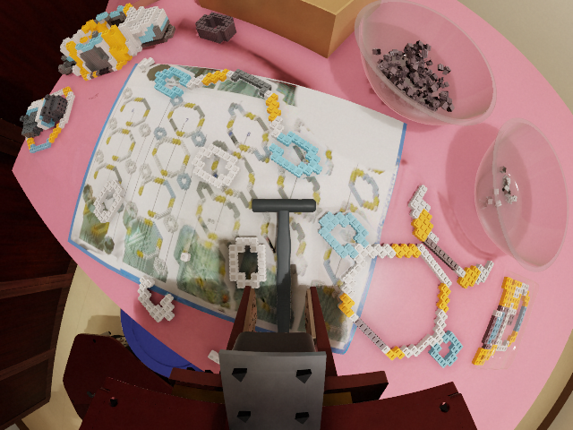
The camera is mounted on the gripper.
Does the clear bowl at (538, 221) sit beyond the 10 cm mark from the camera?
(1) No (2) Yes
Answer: (2)
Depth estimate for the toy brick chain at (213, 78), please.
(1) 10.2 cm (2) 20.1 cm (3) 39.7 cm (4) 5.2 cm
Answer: (2)
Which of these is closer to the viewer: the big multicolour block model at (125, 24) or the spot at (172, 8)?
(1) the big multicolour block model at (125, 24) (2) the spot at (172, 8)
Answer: (1)
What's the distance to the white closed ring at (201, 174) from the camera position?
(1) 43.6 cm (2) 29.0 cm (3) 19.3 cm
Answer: (3)
